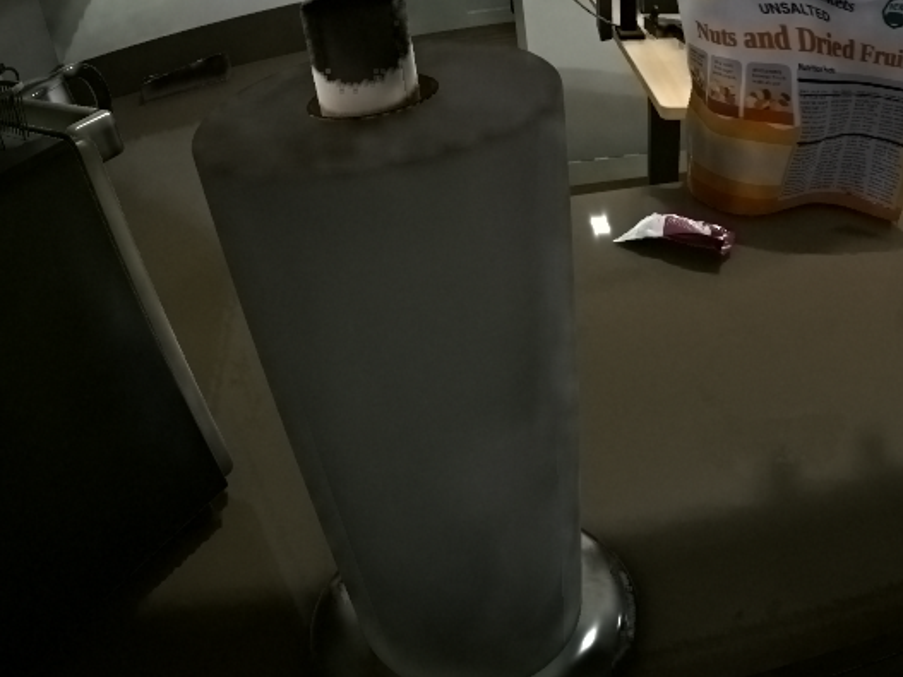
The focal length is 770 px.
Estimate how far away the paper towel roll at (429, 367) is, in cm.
28.1
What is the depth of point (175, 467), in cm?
46.5
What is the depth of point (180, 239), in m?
0.87
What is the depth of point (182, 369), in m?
0.46
